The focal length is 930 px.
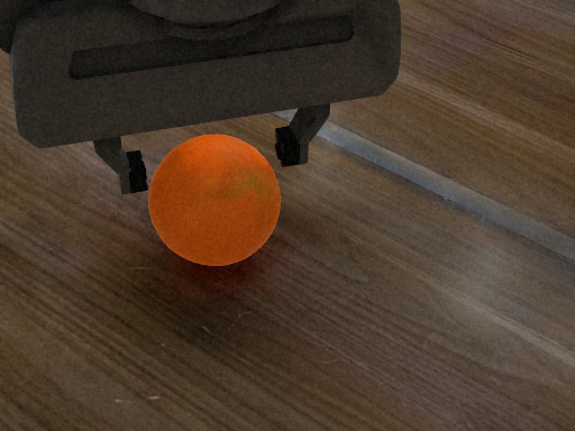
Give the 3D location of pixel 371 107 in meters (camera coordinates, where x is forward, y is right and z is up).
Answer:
(0.688, 0.062, 0.080)

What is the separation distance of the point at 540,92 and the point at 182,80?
1.137ft

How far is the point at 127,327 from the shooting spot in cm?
52.3

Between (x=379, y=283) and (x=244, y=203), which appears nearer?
(x=244, y=203)

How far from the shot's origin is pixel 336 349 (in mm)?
513

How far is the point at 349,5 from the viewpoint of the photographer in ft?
1.48

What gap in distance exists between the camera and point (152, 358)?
50.7 cm

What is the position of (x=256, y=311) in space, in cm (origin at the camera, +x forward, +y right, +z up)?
(53.4, -1.8, -5.5)

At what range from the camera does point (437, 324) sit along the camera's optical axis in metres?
0.53

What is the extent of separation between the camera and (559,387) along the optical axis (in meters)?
0.50

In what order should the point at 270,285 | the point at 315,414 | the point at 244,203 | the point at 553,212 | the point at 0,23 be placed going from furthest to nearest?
1. the point at 553,212
2. the point at 270,285
3. the point at 244,203
4. the point at 315,414
5. the point at 0,23

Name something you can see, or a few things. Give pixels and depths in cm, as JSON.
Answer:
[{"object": "orange ball", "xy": [216, 205], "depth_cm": 50.8}]

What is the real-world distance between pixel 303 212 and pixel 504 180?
0.14 meters

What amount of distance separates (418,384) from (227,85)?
0.19 metres

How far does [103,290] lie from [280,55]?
17.9cm

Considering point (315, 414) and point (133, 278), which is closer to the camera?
point (315, 414)

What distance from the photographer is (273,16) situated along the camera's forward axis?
45.1 centimetres

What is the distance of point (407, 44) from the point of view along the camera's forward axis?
754 millimetres
